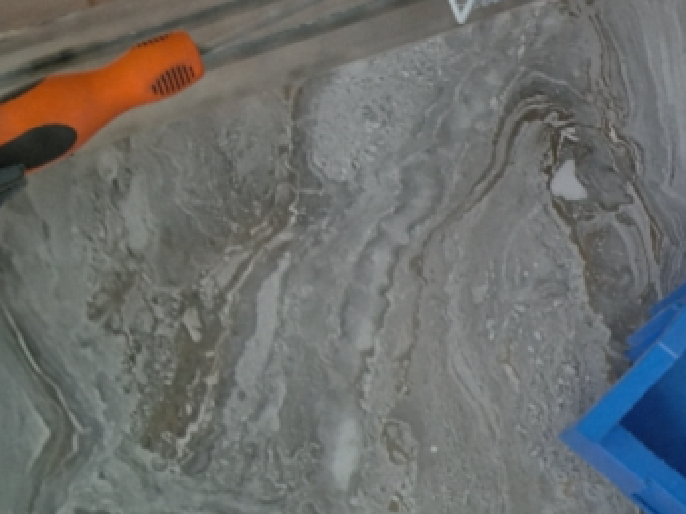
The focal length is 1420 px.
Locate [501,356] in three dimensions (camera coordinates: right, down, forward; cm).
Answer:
(7.7, 4.9, 69.9)

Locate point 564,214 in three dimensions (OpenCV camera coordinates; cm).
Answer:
(11.3, -2.2, 72.1)

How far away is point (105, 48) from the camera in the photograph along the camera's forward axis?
780 millimetres

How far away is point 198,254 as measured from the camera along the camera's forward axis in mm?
699

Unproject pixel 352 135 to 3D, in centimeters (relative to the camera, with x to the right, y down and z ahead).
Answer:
(0.5, -6.2, 72.2)

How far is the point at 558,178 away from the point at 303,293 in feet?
0.475

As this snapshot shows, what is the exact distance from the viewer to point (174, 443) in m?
0.674

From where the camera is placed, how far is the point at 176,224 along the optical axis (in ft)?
2.302

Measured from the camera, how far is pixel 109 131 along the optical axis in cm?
72.9

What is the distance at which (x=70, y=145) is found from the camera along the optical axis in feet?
1.674

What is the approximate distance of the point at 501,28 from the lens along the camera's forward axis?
0.745 meters

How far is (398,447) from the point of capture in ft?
2.240

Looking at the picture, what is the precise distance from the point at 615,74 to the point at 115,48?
272 millimetres

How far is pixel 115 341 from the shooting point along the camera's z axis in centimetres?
68.4

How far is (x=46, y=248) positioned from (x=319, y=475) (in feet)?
0.563
